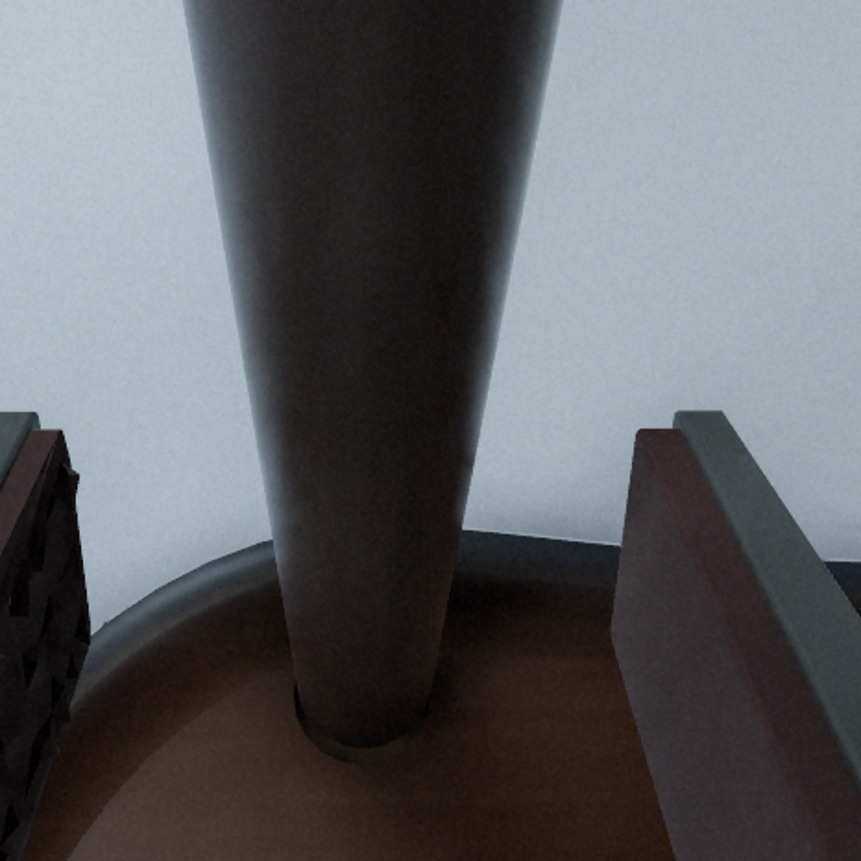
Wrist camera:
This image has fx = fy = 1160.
If the end effector should aim straight at the spot at column 291, row 810, what in-plane move is needed?
Left: 0.7 cm / down: 4.5 cm.
If the end effector should aim straight at the spot at column 594, row 117, what in-plane move is needed?
Right: 3.4 cm / up: 0.8 cm.
Looking down the gripper's axis, how far ahead of the tips is the spot at column 291, row 810?
Approximately 1.5 cm.
